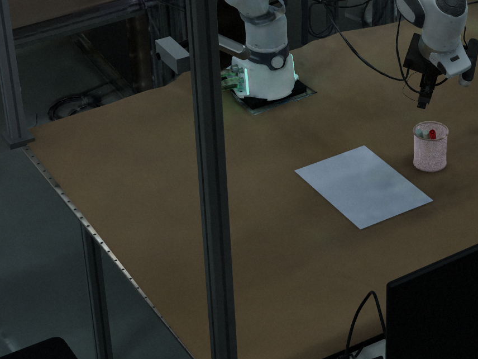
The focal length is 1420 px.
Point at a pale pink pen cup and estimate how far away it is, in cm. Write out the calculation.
Location: (440, 163)
Edge pixels: (430, 121), (430, 172)
Span in pixels = 172 - 121 = 51 px
Actual span ≈ 12.7 cm
Distance = focal length × actual span / span in pixels = 1420 × 12.7 / 51 = 353.6 cm
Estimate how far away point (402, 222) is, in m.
3.363
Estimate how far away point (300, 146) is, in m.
3.663
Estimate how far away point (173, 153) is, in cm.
365.6
